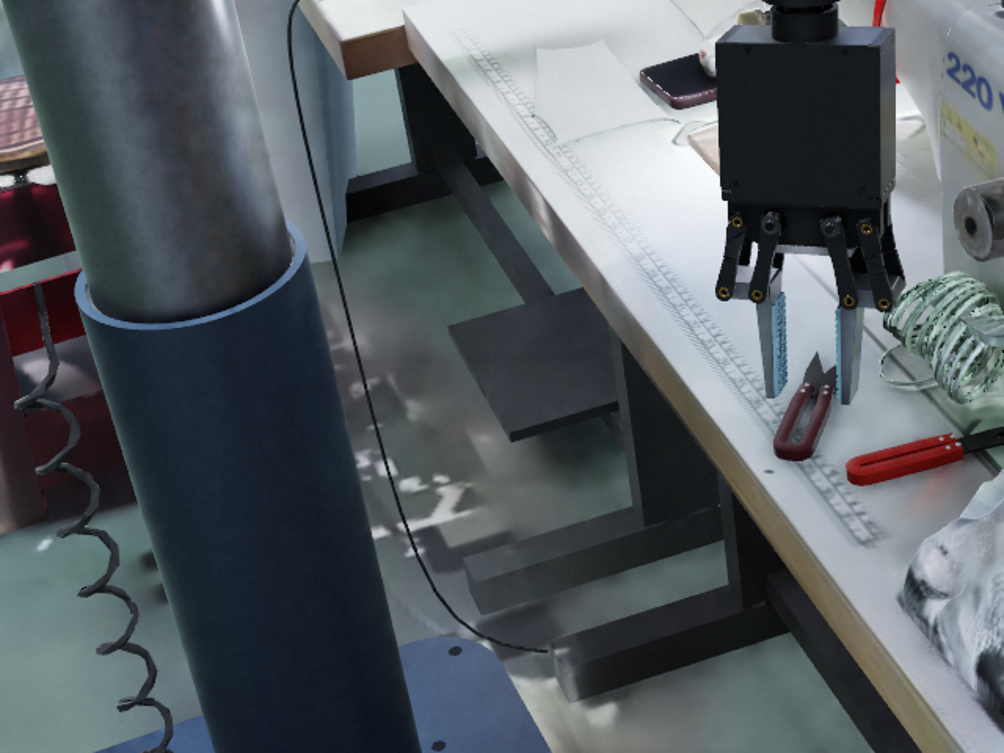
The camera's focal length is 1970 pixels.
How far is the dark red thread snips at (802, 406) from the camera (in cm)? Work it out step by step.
Actual size ≈ 2.6 cm
Edge pixels: (789, 401), (828, 417)
Size in pixels = √((828 − 789)² + (417 − 401)²) = 42 px
Distance = focal length × actual size ÷ size in pixels = 1970 × 2.6 ÷ 42 = 122.0 cm
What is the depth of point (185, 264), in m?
1.235
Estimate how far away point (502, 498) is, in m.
2.460
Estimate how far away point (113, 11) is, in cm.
114.2
